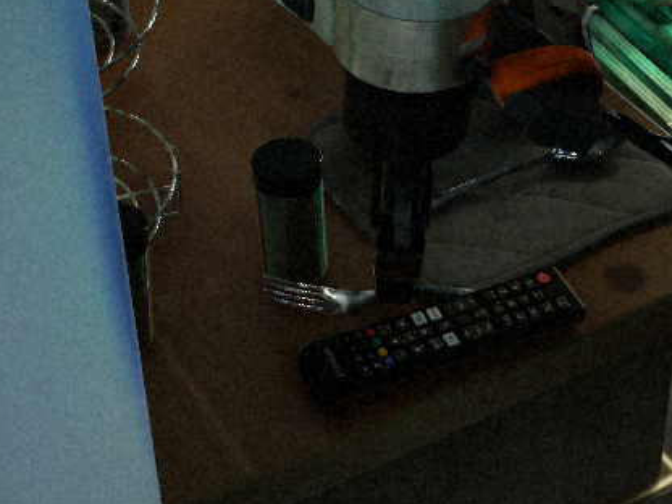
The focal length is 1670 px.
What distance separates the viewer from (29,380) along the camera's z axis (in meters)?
0.636

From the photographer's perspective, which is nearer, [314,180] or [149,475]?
[149,475]

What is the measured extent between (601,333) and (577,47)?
20.4 cm

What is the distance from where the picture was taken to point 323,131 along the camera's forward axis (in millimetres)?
1179

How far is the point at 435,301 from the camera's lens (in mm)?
1052

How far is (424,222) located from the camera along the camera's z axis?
3.103ft

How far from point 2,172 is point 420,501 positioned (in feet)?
2.045

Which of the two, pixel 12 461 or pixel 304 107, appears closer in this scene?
pixel 12 461

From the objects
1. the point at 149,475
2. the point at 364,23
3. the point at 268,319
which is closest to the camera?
the point at 149,475

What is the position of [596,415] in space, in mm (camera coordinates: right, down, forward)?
(184, 116, 1187)

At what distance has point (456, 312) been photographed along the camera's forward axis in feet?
3.307

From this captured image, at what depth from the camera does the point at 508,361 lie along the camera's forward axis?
3.313ft

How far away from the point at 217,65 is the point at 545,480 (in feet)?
1.283

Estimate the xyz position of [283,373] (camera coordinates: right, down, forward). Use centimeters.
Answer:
(-3.2, 7.4, 101.0)

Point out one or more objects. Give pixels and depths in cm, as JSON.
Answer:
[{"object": "wire rack", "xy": [160, 214], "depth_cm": 104.9}, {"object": "fork", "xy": [349, 304], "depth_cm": 104.9}]

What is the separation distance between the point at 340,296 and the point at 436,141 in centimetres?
16.4

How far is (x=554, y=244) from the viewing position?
107.8 cm

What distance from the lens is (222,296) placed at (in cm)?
106.5
